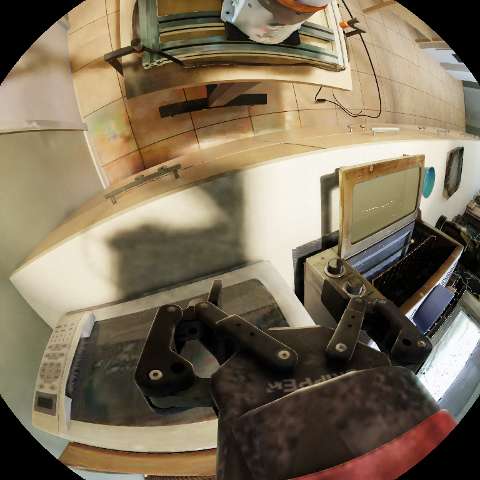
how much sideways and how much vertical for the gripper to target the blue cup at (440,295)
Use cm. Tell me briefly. 35.4 centimeters right and 7.7 centimeters down to line up with the blue cup at (440,295).
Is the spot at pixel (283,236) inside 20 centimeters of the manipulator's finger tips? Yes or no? No.
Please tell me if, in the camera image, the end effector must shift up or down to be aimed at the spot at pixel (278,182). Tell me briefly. Head up to aim at the spot at pixel (278,182).
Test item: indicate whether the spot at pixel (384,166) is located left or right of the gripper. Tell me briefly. Pretty sure it's right.
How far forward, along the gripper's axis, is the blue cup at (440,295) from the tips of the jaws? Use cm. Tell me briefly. 3.2 centimeters from the fingertips.
